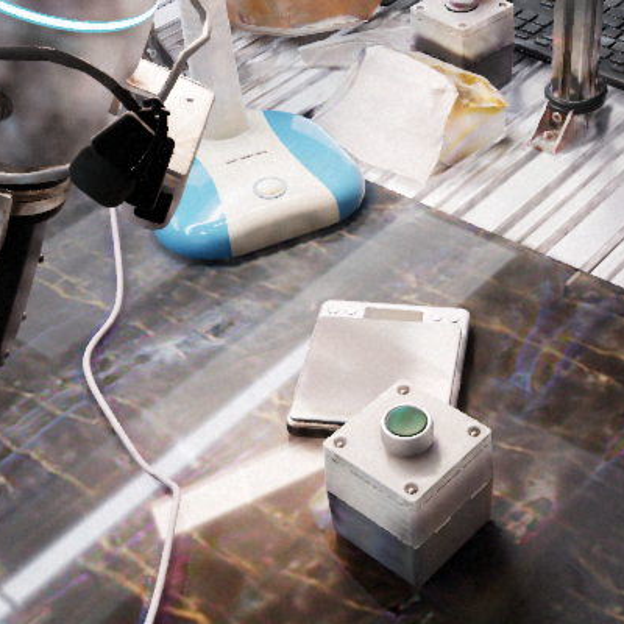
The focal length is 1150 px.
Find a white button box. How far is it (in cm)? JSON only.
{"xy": [417, 501], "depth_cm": 59.5}
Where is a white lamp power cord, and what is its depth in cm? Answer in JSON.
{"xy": [94, 387], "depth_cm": 76.8}
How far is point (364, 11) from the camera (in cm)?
111.9
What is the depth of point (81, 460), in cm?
72.5
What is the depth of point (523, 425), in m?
0.735
